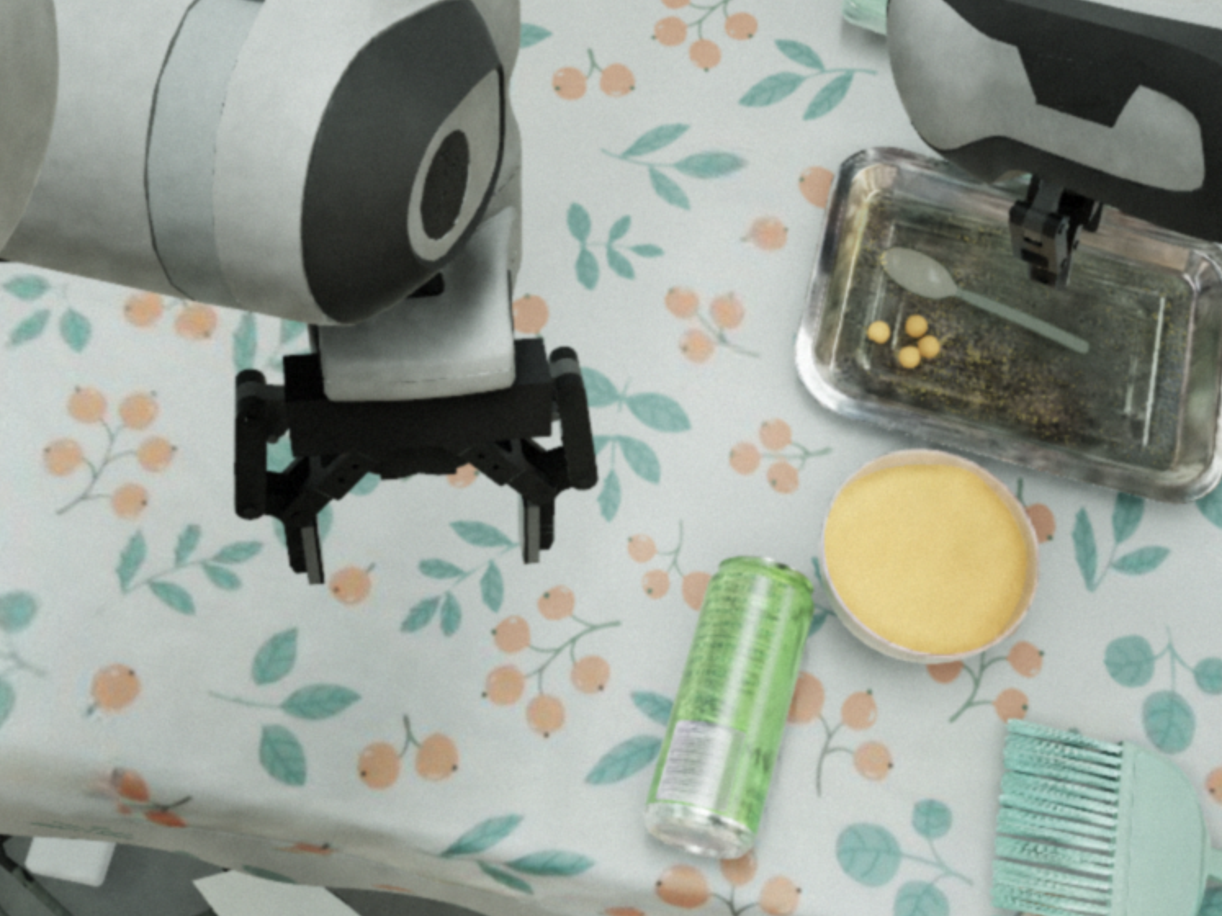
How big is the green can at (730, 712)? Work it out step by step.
True size: about 15.3 cm
Edges: (691, 852), (774, 559)
Size in the image = sqrt((774 - 691)^2 + (852 - 559)^2) = 305 px
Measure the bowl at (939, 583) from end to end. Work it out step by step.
True size: about 11.8 cm
Edges: (817, 556), (1040, 556)
Size in the image = 1040 - 817 = 223 px
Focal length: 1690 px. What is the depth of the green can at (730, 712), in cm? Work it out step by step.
Depth = focal length * true size / size in the image = 1690 * 15.3 / 305 = 84.8 cm
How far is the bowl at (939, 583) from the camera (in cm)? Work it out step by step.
Depth = focal length * true size / size in the image = 1690 * 11.8 / 223 = 89.4 cm
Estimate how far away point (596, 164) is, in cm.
100.0
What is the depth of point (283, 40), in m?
0.455
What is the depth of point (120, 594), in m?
0.856
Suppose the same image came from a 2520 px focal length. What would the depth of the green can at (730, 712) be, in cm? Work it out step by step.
Depth = focal length * true size / size in the image = 2520 * 15.3 / 305 = 126.4 cm
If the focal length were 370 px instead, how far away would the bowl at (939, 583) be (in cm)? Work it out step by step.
Depth = focal length * true size / size in the image = 370 * 11.8 / 223 = 19.6 cm
